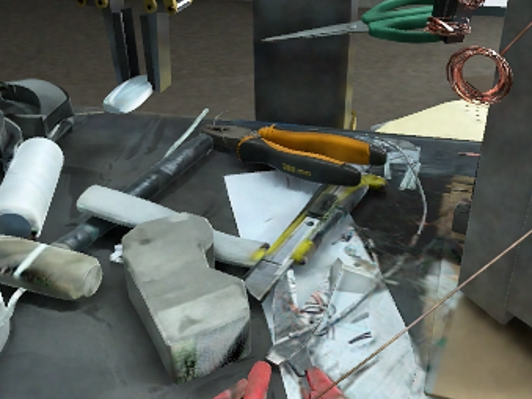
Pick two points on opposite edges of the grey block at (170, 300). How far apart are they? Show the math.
Real size ~ 6.3 cm
Edge pixels: (139, 317), (225, 273)
Apparent size = sqrt((225 - 139)**2 + (317 - 273)**2) = 97 px
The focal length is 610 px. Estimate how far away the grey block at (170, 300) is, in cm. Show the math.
Distance = focal length * real size / apparent size = 610 * 6.3 / 97 = 39.6 cm
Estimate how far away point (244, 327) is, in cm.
35.0
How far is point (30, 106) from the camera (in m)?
0.621
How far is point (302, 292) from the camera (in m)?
0.410
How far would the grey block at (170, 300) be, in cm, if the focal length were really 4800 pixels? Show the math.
Distance = focal length * real size / apparent size = 4800 * 6.3 / 97 = 311.8 cm
